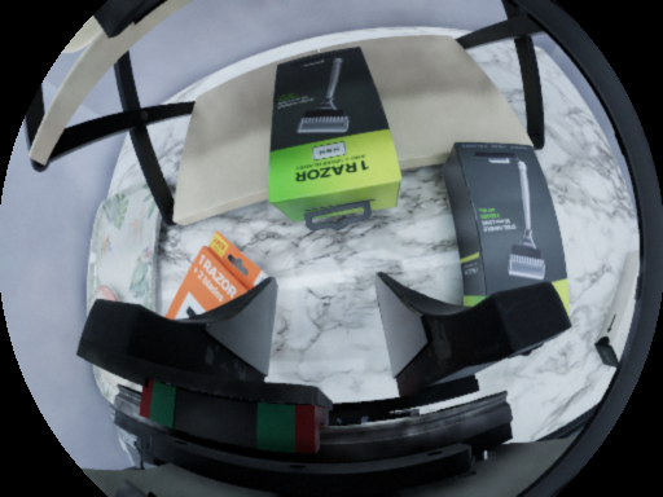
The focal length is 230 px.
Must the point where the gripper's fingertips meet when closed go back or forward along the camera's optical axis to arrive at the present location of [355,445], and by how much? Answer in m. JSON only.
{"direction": "back", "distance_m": 0.119}

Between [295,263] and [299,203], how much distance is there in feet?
0.276

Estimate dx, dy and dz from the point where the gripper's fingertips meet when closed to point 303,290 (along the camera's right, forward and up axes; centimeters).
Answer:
(-2.5, 8.5, -2.7)

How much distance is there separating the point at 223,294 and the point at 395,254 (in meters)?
0.181

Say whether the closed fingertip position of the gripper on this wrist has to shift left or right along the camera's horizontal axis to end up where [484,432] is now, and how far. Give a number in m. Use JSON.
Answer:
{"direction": "right", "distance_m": 0.029}

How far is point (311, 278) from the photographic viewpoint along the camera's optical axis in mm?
230

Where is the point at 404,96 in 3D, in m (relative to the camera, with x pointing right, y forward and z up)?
(0.086, 0.219, 0.178)

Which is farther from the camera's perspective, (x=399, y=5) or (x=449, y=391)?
(x=399, y=5)

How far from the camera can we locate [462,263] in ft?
0.642

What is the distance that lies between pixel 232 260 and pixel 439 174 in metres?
0.254

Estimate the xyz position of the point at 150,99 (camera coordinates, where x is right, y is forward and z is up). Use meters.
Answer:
(-0.451, 0.361, 0.374)

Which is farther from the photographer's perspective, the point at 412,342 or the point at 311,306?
the point at 311,306

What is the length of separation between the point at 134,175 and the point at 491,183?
0.595m

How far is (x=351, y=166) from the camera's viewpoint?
156 millimetres

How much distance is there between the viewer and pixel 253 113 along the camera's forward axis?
0.257m

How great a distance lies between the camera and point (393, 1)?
0.770 feet

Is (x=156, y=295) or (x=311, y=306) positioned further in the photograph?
(x=156, y=295)

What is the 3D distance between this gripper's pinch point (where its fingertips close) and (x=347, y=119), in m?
0.122

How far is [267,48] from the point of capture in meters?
0.333

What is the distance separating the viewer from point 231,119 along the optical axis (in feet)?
0.864

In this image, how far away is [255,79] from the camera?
0.275 metres

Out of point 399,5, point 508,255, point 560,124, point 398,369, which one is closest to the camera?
point 398,369

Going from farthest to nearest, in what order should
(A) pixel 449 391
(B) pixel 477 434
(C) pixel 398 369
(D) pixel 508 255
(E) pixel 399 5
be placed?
1. (E) pixel 399 5
2. (D) pixel 508 255
3. (C) pixel 398 369
4. (A) pixel 449 391
5. (B) pixel 477 434

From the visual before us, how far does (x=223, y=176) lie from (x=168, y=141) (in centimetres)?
23.9

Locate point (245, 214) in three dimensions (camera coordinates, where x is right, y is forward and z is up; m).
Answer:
(-0.103, 0.260, 0.041)

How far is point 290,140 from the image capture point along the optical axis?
17.1cm

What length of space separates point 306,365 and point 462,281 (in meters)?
0.177
